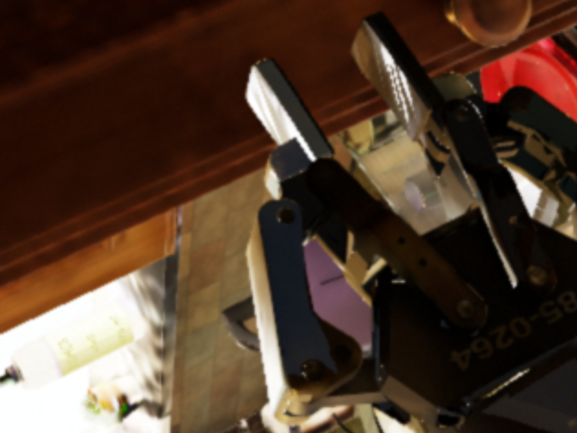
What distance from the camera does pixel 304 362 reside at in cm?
47.0

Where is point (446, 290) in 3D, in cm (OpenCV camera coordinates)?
(4.4, 2.1, 48.2)

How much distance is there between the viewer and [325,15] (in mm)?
567

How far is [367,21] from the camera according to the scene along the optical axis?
52.7 cm

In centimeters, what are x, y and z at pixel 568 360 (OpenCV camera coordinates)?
(7.5, 3.8, 45.7)

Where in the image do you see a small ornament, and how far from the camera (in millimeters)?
(108,406), 2412 millimeters

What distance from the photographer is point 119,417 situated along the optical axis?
242.4cm

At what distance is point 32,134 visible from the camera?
1.734 feet

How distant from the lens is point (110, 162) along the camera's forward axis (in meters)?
0.540

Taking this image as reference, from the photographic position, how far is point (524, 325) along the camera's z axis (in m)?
0.487

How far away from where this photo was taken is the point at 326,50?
568 mm

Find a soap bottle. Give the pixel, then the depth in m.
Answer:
(125,329), 2.270 m
